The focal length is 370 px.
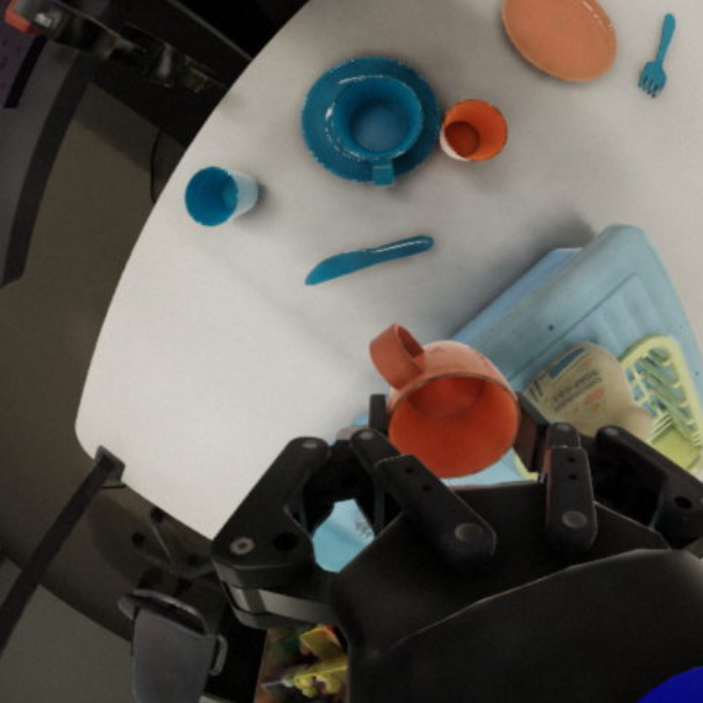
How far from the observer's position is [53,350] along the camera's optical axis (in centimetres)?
116.6

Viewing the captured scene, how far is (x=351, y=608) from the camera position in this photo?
0.193ft

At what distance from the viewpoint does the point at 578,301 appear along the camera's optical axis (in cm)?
18.0

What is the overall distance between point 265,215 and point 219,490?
1.059ft

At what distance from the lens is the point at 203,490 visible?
0.423 meters

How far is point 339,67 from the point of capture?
0.216 meters

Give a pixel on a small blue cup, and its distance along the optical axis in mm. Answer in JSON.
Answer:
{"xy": [218, 187], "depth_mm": 260}

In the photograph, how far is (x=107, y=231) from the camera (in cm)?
95.3

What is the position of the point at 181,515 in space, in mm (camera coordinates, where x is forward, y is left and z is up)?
(454, 242, -224)

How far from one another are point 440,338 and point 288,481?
236mm

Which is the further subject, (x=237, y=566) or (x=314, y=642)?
(x=314, y=642)

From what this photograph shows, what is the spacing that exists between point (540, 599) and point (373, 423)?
103 millimetres

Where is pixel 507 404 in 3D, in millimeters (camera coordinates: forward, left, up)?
(154, -69, -23)

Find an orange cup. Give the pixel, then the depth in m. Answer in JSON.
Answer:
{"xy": [431, 407], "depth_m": 0.189}

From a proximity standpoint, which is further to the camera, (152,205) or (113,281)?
(113,281)

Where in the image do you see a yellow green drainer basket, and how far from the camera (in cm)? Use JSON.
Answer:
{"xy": [684, 445], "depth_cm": 22.5}

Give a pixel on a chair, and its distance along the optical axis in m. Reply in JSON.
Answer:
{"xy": [174, 642], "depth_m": 1.118}

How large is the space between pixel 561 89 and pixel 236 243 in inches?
11.41

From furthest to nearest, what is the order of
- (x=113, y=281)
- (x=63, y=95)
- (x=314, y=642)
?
(x=314, y=642)
(x=113, y=281)
(x=63, y=95)

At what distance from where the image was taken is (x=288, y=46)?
21.7cm

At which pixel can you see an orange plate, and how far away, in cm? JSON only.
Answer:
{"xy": [548, 3], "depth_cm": 17.1}

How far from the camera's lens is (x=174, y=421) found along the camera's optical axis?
0.378 meters
